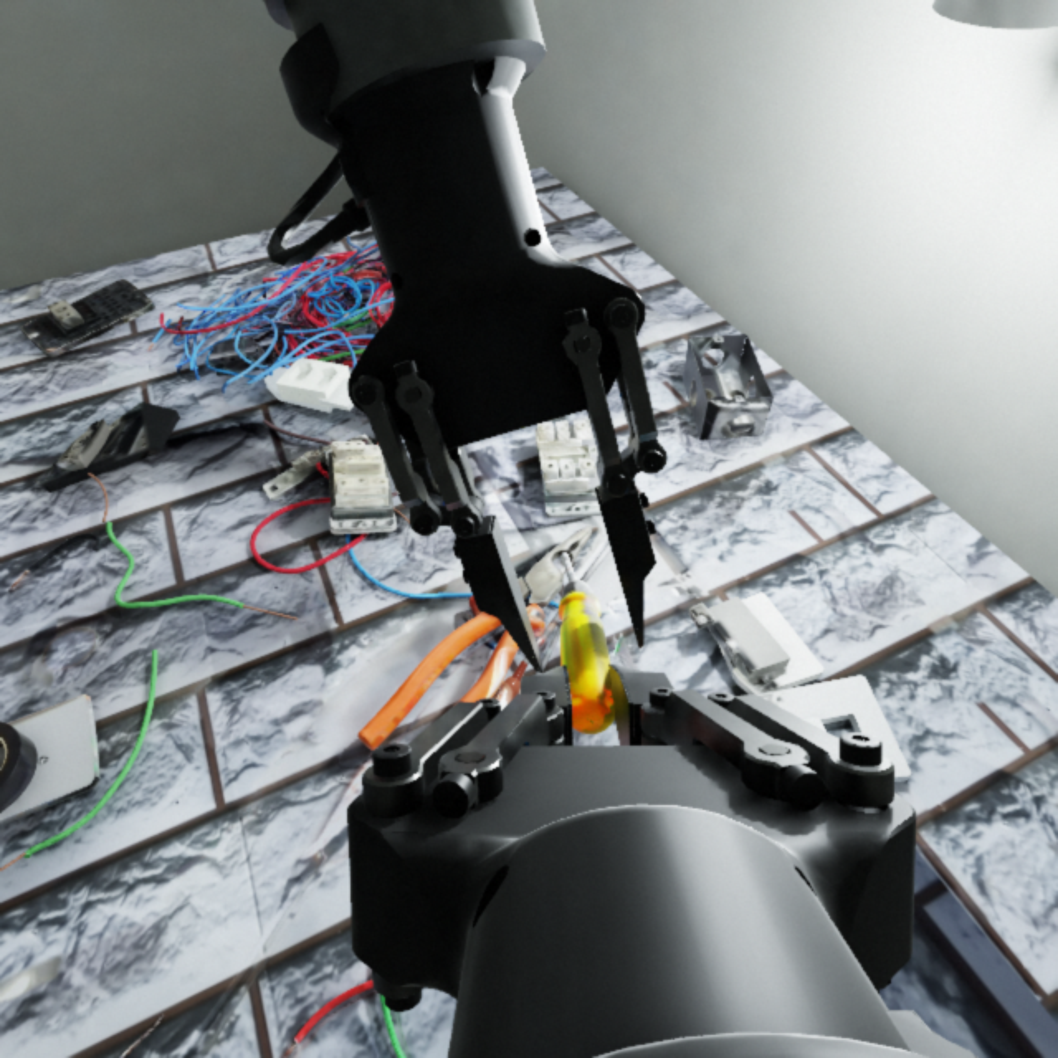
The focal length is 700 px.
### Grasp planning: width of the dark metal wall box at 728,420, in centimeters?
7.1 centimeters.

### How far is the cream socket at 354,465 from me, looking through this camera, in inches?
21.4 inches.

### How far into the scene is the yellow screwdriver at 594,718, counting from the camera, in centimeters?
20.8 centimeters.

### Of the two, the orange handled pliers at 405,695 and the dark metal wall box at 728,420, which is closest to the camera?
The orange handled pliers.

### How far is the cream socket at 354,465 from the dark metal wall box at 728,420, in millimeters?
311 millimeters.

